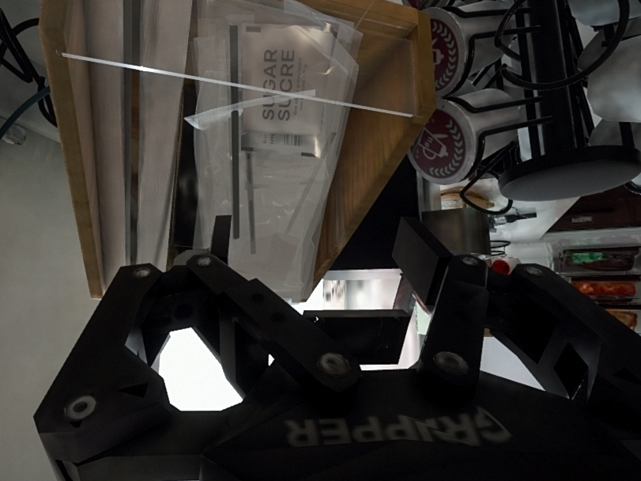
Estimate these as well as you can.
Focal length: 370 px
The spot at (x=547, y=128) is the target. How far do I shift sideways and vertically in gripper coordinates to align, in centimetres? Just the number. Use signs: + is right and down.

15.2, -3.0

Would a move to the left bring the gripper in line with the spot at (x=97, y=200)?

Yes.

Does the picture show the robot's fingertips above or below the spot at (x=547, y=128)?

Below.

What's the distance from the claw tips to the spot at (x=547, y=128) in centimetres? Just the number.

16.8

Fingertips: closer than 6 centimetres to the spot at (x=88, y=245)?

No.

